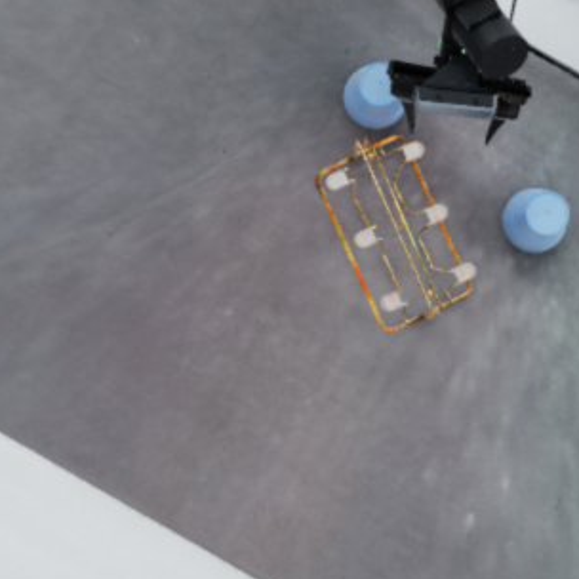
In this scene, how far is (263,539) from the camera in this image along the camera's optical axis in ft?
7.90

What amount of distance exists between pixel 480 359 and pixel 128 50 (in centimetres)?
60.9

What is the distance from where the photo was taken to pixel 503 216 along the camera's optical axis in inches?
95.63

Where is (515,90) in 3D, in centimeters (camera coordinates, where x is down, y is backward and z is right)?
(-23.4, -219.0, 26.6)

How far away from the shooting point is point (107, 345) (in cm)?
241.6

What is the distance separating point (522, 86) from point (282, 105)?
37.3 cm

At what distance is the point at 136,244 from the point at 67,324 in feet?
0.44

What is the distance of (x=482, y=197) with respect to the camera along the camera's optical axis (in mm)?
2433

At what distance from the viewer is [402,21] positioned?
244.2cm

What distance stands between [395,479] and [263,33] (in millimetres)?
604

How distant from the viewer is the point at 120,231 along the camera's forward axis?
242.3cm

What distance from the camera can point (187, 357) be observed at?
2.42 meters

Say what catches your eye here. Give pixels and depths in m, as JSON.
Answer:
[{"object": "gold wire cup rack", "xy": [389, 299], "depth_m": 2.283}]

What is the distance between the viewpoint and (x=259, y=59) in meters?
2.44

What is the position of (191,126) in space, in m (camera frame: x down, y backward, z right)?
(-0.212, -2.431, -0.127)
